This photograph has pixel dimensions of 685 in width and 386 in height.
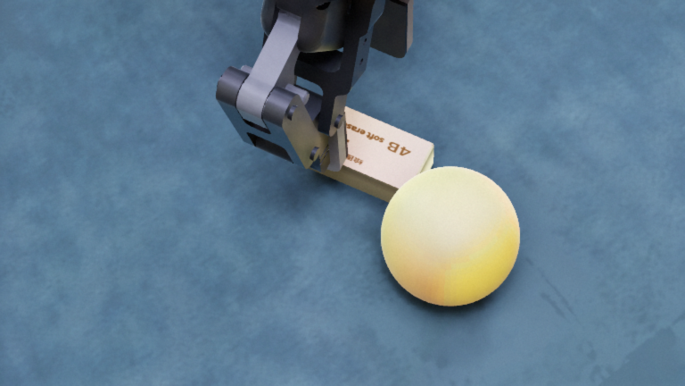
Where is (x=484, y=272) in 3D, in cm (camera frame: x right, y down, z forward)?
(5.0, 2.8, 67.9)

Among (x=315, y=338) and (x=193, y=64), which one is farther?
(x=193, y=64)

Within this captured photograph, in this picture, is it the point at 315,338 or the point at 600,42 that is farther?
the point at 600,42

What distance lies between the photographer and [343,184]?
73.5 centimetres

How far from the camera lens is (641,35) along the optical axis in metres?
0.763

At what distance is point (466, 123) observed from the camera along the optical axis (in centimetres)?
74.6

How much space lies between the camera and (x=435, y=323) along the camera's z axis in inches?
27.80

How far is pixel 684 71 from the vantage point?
0.755 meters

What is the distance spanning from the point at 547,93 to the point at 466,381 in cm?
12.6

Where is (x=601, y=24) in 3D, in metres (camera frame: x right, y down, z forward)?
(0.103, -0.067, 0.766)

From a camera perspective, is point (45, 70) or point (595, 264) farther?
point (45, 70)

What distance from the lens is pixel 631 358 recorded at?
697 millimetres

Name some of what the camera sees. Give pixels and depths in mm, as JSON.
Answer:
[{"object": "smooth yellow ovoid", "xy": [464, 221], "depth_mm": 674}]

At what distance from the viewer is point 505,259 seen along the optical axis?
0.683m

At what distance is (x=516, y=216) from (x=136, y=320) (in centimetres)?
14.5

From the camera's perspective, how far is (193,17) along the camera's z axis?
0.774m

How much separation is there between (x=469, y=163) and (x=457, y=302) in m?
0.071

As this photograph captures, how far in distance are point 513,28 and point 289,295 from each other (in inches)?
5.74
